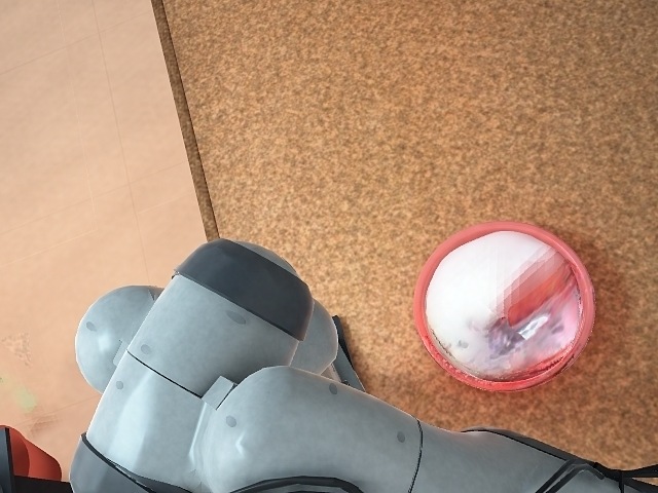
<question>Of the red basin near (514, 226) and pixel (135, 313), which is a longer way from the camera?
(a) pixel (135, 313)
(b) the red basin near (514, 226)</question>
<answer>b</answer>
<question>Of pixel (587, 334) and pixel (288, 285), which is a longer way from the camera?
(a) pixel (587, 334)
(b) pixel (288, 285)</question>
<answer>a</answer>
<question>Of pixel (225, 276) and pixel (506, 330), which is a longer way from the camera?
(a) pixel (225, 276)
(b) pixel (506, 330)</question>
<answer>b</answer>
